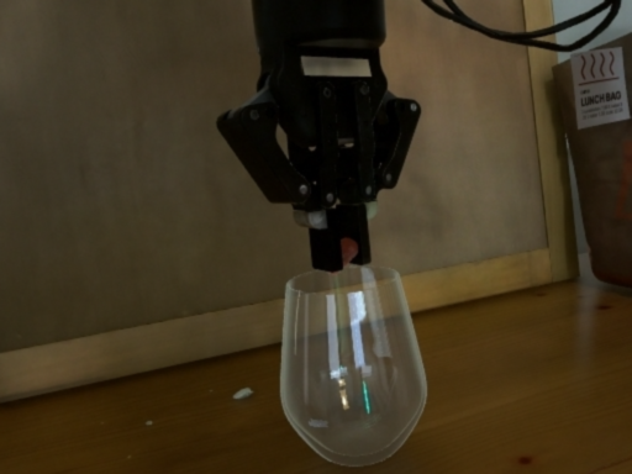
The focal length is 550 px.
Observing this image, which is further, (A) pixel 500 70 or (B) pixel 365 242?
(A) pixel 500 70

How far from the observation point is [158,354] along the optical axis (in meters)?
0.511

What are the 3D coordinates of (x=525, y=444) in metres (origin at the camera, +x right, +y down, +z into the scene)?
(0.127, 0.126, 0.330)

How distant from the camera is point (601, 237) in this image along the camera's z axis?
0.601 m

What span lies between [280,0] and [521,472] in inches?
11.24

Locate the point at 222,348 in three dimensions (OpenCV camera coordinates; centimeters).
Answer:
(-9.1, 10.9, 53.1)

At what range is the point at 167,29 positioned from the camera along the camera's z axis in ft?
1.674

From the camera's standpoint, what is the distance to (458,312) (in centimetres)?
59.3

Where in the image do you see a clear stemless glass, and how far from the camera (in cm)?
(338, 331), 29.7 cm

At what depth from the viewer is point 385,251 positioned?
590 mm

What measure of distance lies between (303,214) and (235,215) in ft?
0.777

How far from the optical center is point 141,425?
16.07 inches

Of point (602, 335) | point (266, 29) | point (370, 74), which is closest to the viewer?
point (266, 29)

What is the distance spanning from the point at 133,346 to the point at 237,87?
0.266 m

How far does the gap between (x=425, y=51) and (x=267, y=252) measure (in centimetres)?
28.3

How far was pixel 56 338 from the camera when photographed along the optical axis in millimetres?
484

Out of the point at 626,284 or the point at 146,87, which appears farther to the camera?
the point at 626,284

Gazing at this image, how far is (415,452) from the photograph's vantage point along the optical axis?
335 mm
